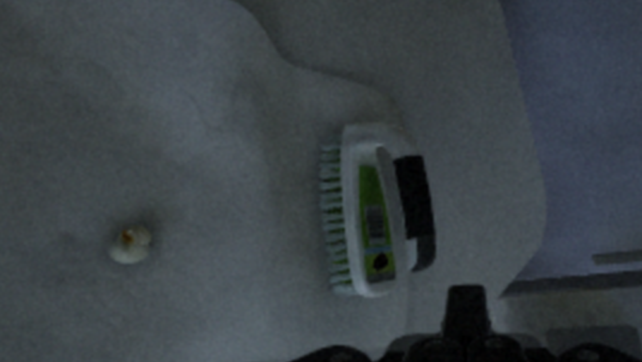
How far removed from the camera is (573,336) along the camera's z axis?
134.3 centimetres

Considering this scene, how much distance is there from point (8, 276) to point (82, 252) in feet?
0.088

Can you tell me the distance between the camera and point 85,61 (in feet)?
0.902

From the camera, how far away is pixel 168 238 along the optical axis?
280 millimetres

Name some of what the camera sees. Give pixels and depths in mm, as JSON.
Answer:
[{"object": "white brush", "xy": [362, 226], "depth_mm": 337}]

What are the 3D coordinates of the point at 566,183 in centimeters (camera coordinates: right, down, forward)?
(57.2, 0.1, 120.6)

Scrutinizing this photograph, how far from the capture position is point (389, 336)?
0.376 m

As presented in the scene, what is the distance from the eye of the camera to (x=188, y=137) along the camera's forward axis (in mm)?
296

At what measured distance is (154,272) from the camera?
10.75 inches

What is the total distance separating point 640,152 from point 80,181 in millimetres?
1130

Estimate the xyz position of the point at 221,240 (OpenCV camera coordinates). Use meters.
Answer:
(-0.043, 0.031, 0.293)

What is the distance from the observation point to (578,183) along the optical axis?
1.187 meters

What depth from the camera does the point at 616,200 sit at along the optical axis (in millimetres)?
1138

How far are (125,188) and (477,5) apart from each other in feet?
1.436

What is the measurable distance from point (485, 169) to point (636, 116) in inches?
29.28
